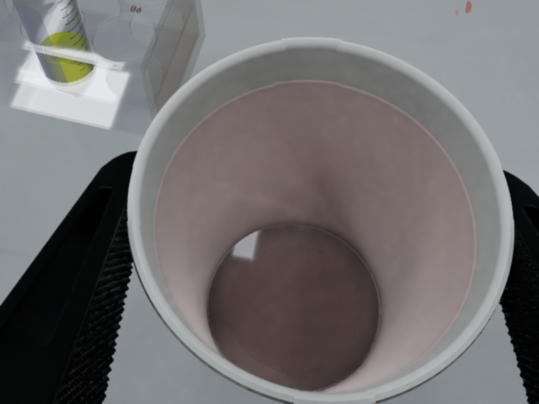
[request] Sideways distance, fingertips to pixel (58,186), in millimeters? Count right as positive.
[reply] -126
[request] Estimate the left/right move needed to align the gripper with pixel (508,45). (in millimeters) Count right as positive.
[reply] 139
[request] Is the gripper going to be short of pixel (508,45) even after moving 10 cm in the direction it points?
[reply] yes
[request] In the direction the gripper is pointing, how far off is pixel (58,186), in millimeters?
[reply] 139
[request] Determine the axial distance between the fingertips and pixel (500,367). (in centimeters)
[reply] 5.8
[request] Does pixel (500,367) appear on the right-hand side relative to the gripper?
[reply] yes
